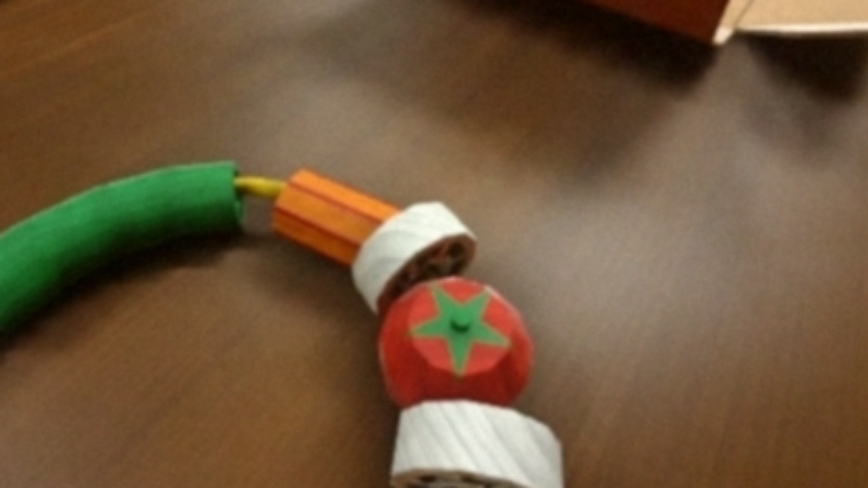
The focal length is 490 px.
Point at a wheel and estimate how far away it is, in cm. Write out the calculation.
Pixel: (381, 264)
Endpoints: (355, 284), (464, 227)
Size in the image = √((464 - 355)² + (284 - 227)²) = 123 px
True size ≈ 3.2 cm
Depth = focal length · true size / size in the image = 490 · 3.2 / 123 = 12.7 cm
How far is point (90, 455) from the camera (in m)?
0.111
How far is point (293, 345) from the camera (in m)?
0.132
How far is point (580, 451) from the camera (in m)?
0.116
